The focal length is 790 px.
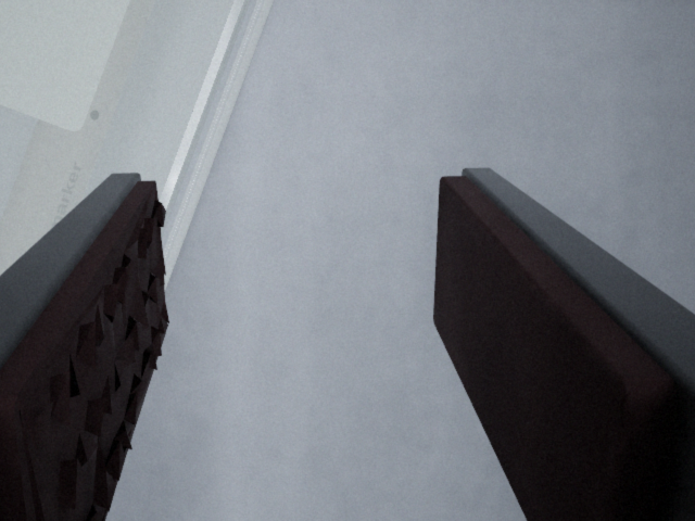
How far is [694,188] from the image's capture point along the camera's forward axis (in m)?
0.167

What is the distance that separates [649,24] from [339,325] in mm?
89

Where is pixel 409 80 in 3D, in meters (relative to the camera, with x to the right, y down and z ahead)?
(0.013, -0.036, 0.160)

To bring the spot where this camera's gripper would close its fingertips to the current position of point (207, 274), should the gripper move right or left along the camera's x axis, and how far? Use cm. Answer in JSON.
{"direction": "left", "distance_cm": 2.2}

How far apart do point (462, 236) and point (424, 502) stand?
0.309ft

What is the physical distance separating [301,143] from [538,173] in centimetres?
4.9

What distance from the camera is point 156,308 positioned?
3.51 inches

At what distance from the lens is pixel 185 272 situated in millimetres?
156

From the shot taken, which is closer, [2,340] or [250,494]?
[2,340]

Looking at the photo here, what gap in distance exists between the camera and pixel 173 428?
15.7 centimetres

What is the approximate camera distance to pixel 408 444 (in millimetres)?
162

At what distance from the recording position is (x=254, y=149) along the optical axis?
0.516 feet

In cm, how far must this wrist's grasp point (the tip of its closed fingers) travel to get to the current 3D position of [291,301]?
6.2

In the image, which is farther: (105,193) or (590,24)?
(590,24)

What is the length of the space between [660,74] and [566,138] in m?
0.024

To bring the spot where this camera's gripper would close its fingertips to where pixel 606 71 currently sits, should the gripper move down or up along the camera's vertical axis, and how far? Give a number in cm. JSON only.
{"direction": "up", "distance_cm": 3.8}

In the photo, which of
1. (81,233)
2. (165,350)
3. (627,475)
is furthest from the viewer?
(165,350)

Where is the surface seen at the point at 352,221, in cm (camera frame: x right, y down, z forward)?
(0.1, -0.8, 16.0)

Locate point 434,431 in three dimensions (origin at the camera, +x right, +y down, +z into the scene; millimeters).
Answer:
(18, 35, 163)

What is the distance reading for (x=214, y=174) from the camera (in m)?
0.157

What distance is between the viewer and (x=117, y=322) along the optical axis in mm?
69

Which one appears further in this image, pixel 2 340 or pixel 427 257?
pixel 427 257

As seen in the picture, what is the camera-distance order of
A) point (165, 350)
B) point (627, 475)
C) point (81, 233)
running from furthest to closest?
point (165, 350) > point (81, 233) > point (627, 475)

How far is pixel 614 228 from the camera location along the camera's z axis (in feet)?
0.543

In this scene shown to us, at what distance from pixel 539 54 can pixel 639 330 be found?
12.3cm

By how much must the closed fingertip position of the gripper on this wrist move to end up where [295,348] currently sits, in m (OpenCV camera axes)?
(-0.005, 0.019, 0.062)
